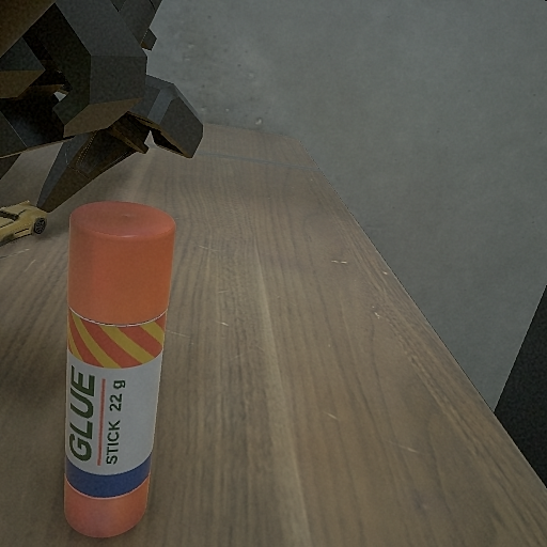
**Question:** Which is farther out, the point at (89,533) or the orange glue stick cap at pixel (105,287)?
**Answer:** point at (89,533)

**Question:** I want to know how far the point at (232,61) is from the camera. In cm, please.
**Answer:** 86.6

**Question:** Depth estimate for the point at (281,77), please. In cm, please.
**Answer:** 88.2

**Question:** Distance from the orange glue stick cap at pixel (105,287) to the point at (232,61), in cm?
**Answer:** 80.7

